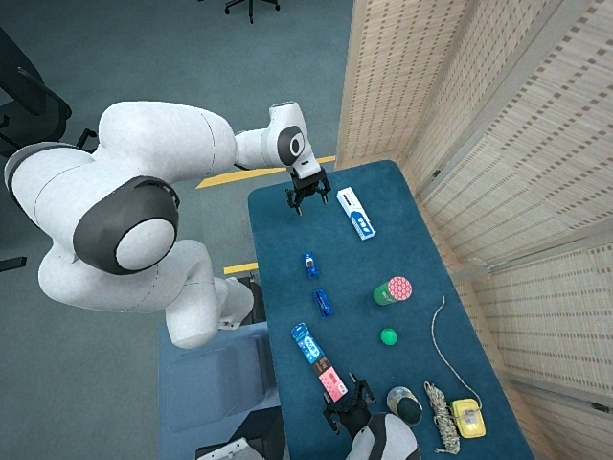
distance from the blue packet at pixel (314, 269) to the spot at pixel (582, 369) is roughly 858 mm
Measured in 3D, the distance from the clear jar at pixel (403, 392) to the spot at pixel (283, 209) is 766 mm.
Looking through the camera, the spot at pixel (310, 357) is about 782 mm away.
